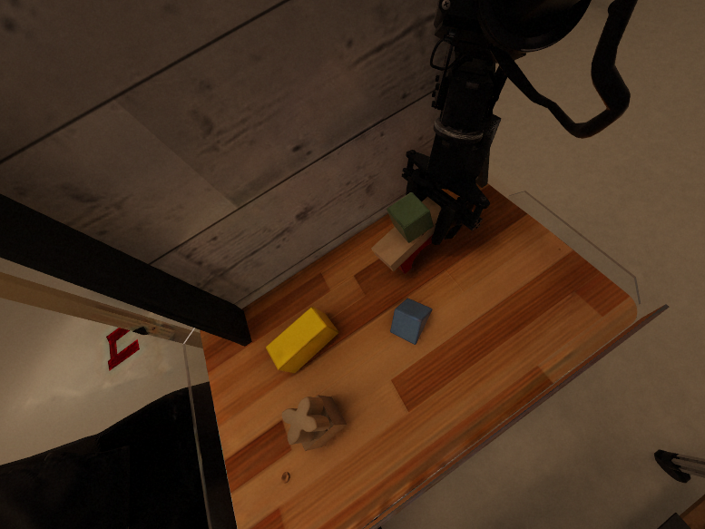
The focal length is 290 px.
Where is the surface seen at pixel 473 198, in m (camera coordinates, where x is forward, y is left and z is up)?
(0.227, -0.104, 0.056)

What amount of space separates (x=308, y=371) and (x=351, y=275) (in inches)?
4.32

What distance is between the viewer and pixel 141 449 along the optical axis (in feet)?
1.396

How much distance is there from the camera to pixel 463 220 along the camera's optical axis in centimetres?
24.5

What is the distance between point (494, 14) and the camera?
109mm

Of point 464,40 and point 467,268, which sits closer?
point 464,40

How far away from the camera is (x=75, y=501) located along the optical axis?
32.0 centimetres

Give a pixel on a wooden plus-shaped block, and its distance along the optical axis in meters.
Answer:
(310, 406), 0.235 meters

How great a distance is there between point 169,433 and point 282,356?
308mm

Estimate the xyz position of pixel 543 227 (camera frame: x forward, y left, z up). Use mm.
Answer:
(279, -206, 39)

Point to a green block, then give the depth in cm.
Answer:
[411,226], 24.8 cm

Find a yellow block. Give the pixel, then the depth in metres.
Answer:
(303, 337), 0.291 metres

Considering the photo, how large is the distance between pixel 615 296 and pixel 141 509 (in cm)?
52.5

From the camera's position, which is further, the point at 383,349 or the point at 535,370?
the point at 383,349

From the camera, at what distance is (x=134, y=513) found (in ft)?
1.148

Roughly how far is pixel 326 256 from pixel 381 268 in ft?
0.248

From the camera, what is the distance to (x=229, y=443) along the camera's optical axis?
0.306 metres

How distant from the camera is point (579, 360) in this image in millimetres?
220

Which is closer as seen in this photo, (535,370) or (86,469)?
(535,370)

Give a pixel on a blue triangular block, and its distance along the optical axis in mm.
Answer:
(413, 322), 272 mm

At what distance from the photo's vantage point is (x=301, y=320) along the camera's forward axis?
301mm
